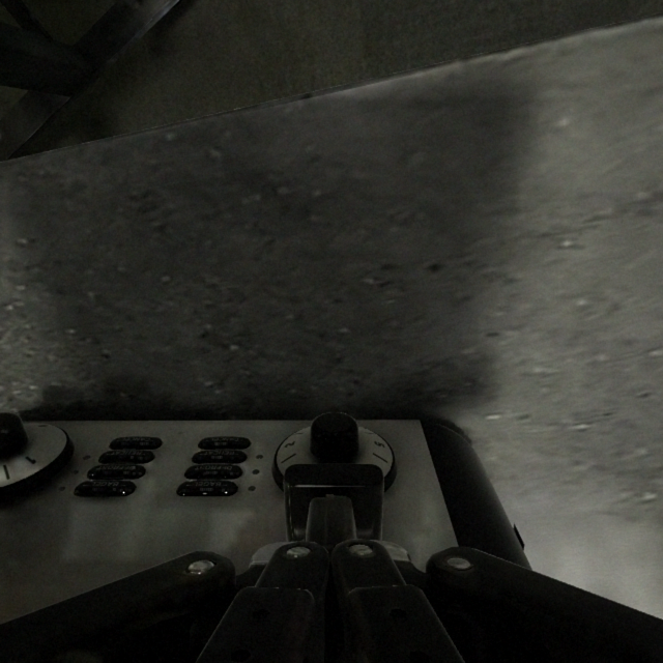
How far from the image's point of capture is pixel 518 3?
0.987m

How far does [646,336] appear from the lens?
22.7 cm

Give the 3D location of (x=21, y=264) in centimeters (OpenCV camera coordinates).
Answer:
(-14.3, -3.1, 21.7)

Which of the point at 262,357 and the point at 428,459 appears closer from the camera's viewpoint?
the point at 428,459

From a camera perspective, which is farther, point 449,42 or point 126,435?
point 449,42

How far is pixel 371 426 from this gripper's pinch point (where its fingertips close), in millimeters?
87

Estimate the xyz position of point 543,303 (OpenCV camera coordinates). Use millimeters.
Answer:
(100, -13, 221)

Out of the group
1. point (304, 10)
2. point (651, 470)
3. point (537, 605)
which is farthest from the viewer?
point (304, 10)

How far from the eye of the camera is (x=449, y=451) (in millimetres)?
208

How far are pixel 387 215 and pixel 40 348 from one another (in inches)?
7.10

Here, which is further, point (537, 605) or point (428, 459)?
point (428, 459)

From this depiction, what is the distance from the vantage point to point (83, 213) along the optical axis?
209 mm

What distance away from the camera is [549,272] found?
21.6cm

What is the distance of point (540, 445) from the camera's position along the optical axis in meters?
0.250

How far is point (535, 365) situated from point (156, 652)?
0.202 m

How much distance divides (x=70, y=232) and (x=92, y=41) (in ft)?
3.161

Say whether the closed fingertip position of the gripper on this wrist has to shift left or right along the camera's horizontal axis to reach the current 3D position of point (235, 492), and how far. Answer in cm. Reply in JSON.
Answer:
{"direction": "left", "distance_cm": 3.7}

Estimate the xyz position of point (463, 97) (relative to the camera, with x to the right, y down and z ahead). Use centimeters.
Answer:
(5.3, -9.5, 19.0)

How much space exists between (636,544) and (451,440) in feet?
0.502

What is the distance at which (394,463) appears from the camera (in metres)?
0.190

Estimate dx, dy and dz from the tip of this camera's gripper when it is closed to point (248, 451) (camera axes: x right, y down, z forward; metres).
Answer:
(-0.036, -0.006, 0.066)

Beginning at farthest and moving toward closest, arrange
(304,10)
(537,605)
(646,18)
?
(304,10) → (646,18) → (537,605)

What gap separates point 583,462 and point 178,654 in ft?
0.773

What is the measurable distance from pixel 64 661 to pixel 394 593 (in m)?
0.048

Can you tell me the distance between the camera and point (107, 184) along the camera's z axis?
20.4cm

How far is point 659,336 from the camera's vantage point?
0.227m

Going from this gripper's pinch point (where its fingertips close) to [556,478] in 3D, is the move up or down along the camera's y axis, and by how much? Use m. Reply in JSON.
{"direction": "down", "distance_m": 0.021}
